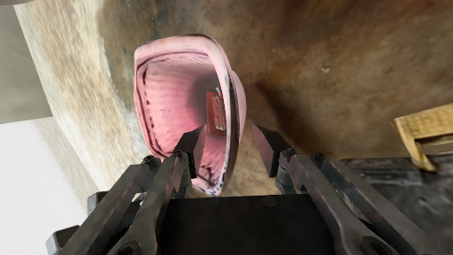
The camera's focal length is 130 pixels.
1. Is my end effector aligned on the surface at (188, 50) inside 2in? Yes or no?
no
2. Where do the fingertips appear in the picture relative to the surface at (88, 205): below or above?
The fingertips appear above the surface at (88, 205) in the picture.
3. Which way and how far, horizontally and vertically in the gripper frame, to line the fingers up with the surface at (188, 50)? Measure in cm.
It's 4.8cm left and 7.5cm up.
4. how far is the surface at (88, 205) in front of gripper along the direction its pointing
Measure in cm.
5.6cm in the pointing direction.
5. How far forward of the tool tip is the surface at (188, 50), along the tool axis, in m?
Approximately 0.061m.
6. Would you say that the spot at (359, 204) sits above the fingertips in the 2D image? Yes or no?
No.
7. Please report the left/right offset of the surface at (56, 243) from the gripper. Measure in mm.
Looks like 328mm left.
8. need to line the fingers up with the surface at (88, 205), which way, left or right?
It's left for the surface at (88, 205).
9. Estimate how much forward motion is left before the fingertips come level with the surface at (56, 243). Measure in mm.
Around 23mm forward.
